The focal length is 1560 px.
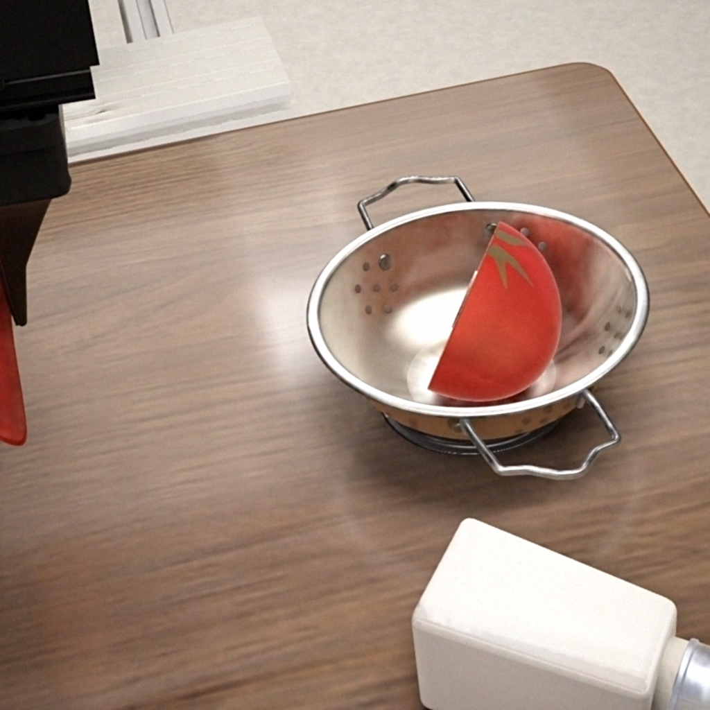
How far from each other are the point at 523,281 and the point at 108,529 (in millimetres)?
139

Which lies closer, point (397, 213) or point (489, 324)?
point (489, 324)

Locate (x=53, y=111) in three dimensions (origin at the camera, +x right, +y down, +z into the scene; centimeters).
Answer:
(-6.4, -5.2, 33.0)

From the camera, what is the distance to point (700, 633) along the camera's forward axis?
1.313 ft

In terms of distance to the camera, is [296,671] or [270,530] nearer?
[296,671]

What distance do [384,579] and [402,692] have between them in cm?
3.8

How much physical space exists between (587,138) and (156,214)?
162 millimetres

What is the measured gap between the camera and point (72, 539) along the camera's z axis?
0.448 meters

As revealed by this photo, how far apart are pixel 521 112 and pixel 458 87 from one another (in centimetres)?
3.2

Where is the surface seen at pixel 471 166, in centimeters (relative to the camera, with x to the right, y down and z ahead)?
(4.3, -6.9, 57.3)

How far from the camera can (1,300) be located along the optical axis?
1.410ft

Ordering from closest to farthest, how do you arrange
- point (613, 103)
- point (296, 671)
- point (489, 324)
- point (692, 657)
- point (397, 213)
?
point (692, 657) → point (296, 671) → point (489, 324) → point (397, 213) → point (613, 103)

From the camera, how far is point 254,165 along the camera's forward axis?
1.927 ft

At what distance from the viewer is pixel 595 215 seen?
542mm

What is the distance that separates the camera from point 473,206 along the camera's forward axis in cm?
49.1

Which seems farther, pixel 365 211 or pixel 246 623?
pixel 365 211

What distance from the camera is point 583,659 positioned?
0.359 m

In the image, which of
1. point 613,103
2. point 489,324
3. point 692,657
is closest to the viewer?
point 692,657

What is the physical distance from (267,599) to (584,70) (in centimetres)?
28.7

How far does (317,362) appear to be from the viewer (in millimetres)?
496

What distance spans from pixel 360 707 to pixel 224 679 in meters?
0.037

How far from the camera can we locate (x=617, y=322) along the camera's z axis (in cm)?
46.1

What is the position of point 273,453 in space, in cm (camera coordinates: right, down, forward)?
(-2.4, 2.9, 46.7)
